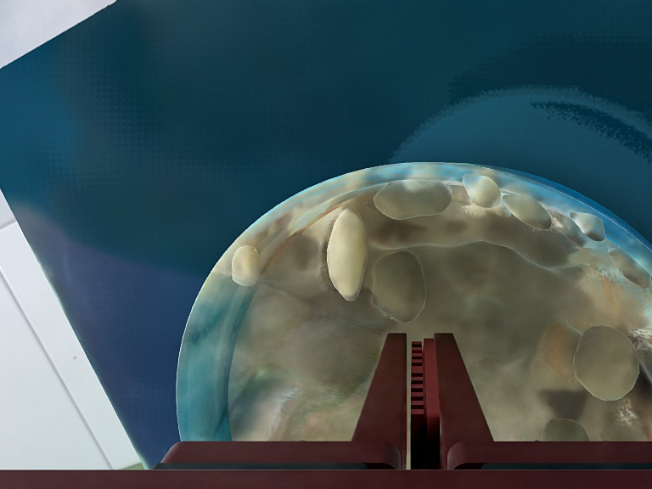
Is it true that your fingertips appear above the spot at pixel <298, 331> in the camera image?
No.
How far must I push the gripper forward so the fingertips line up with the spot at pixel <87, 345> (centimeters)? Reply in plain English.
Ignoring sideways offset, the spot at pixel <87, 345> is ahead of the fingertips along the gripper's axis by 8.5 cm.
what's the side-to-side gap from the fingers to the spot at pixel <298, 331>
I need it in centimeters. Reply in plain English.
Laterally, the spot at pixel <298, 331> lies away from the gripper tips by 2.6 cm to the left.
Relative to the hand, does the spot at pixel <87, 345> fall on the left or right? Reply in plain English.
With respect to the fingers, the spot at pixel <87, 345> is located on the left.
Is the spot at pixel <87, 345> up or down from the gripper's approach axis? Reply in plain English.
In gripper coordinates, the vertical direction toward the spot at pixel <87, 345> is down.
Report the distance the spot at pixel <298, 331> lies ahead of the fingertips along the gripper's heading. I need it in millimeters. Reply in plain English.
In the pointing direction, the distance still to close between the jaws and the spot at pixel <298, 331> is 14 mm.
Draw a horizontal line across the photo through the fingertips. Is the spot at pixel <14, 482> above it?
No.
